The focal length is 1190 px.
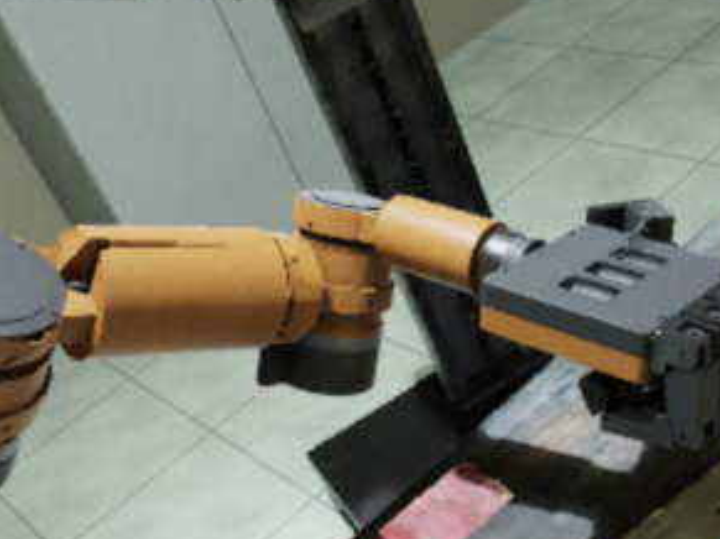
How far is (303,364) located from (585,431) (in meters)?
0.238

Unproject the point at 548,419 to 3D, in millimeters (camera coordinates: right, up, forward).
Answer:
(154, -123, 963)

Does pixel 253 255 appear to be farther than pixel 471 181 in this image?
No

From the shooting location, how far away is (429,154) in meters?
1.470

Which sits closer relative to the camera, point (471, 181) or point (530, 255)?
point (530, 255)

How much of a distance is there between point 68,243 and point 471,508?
0.362m

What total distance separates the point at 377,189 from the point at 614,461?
60.3 centimetres

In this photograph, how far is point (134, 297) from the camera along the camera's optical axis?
744 mm

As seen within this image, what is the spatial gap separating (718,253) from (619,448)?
0.825ft

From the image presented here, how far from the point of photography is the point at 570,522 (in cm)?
85.9

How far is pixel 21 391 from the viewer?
29.02 inches

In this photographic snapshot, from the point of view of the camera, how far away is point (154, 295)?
0.752 m

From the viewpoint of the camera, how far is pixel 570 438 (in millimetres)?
933

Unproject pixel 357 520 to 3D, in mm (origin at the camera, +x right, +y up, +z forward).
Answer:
(-3, -330, 1551)

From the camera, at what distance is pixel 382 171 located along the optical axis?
57.21 inches

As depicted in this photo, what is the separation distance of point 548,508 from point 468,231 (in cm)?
23.6

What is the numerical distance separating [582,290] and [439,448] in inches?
35.86

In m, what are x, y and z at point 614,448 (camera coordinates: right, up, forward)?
(0.197, -0.139, 0.905)

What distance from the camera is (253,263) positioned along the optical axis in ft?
2.622

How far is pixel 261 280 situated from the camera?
79.8 centimetres
